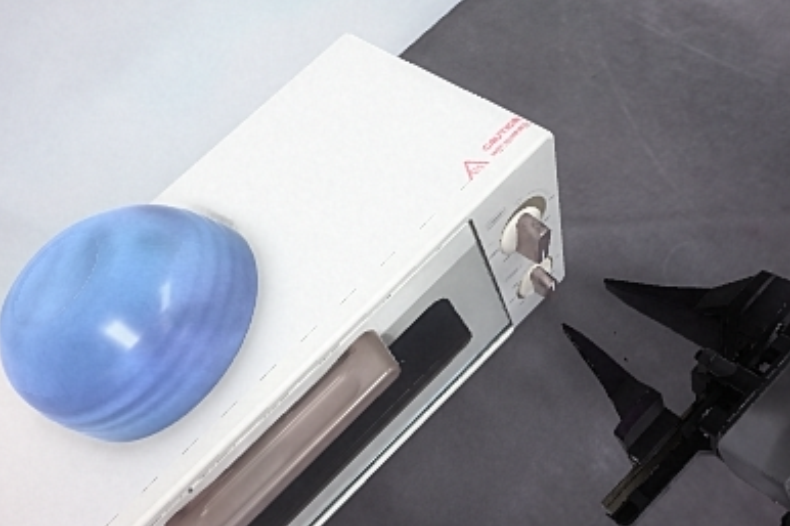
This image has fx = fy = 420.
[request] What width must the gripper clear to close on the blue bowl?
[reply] It measures about 4.5 inches.
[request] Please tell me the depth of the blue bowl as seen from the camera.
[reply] Its depth is about 7.3 inches.
